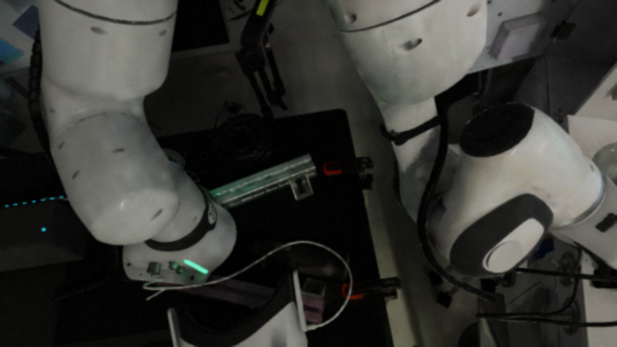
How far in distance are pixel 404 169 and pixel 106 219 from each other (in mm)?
335

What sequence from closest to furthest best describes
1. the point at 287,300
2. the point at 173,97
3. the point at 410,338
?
the point at 287,300 < the point at 410,338 < the point at 173,97

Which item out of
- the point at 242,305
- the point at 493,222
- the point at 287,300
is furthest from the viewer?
the point at 242,305

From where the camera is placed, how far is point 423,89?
0.954ft

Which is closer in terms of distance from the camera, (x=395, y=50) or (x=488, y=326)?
(x=395, y=50)

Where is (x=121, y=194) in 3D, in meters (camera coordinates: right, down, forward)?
(-0.183, 0.020, 0.374)

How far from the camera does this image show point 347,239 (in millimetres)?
765

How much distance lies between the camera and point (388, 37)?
262mm

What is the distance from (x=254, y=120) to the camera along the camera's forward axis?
0.896m

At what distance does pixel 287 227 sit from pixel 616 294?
0.551 meters

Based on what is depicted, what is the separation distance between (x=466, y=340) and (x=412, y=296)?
22.6cm

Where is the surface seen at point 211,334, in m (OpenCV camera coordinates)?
(-0.139, 0.231, 0.546)

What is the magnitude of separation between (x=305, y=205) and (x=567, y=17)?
0.695 m

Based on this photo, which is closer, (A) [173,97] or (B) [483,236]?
(B) [483,236]

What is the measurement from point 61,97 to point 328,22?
1956 millimetres

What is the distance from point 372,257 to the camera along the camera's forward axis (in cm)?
75.2

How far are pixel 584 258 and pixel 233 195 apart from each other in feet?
2.047

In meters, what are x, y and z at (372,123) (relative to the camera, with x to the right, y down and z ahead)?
(0.303, -0.235, 1.802)

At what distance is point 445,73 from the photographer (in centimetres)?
27.9

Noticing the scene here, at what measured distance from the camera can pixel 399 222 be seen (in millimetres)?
1563

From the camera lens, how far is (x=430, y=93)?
301 millimetres

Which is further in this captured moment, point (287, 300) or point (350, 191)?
point (350, 191)

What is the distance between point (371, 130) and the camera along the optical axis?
178.5cm
